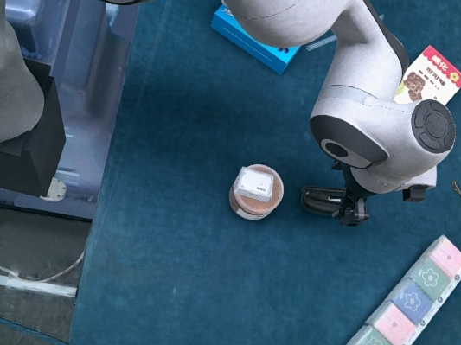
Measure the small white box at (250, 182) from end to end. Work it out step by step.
True size ≈ 6.1 cm
Edges: (237, 179), (272, 189)
Size in the image = √((272 − 237)² + (189 − 179)²) = 36 px
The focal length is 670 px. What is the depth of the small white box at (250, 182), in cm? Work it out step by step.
Depth = focal length × true size ÷ size in the image = 670 × 6.1 ÷ 36 = 113.5 cm
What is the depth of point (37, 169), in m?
1.224
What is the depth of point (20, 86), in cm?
100.3
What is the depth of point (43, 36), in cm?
122.3
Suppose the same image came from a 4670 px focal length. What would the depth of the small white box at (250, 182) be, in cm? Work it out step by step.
Depth = focal length × true size ÷ size in the image = 4670 × 6.1 ÷ 36 = 791.3 cm
